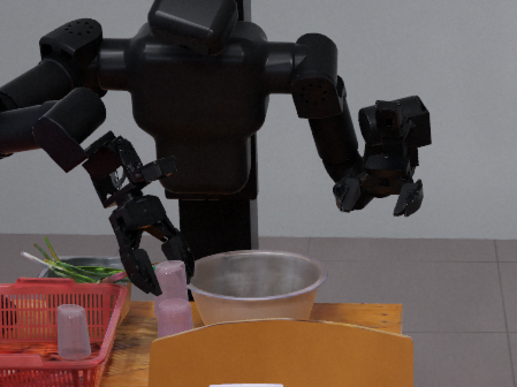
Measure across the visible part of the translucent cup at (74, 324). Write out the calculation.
Actual span ≈ 10.1 cm
Opposite edges: (74, 304), (74, 359)
Span in pixels = 359 - 304 = 55 px
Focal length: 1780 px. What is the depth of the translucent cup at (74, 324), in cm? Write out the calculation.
Distance = focal length × actual span / span in pixels = 1780 × 10.1 / 55 = 326.9 cm
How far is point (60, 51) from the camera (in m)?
3.368
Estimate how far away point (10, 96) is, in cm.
327.9
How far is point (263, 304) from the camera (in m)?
3.261
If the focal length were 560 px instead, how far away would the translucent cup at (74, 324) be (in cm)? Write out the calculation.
Distance = focal length × actual span / span in pixels = 560 × 10.1 / 55 = 102.8 cm
